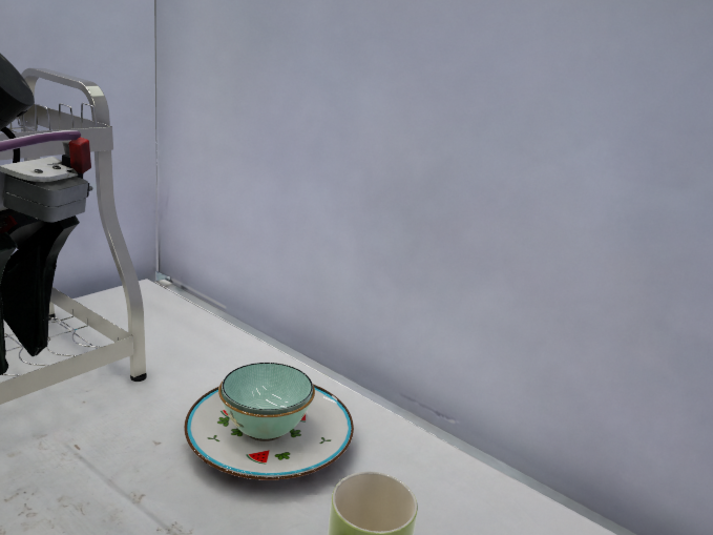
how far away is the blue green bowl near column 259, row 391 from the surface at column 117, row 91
I'd say 25.6 in.
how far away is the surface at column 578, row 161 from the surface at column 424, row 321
I'd say 12.4 in.
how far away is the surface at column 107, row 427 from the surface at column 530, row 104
I'd say 26.3 in.
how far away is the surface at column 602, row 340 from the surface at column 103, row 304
I'd say 33.6 in.
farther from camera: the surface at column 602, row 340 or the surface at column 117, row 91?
The surface at column 117, row 91 is the farther one.
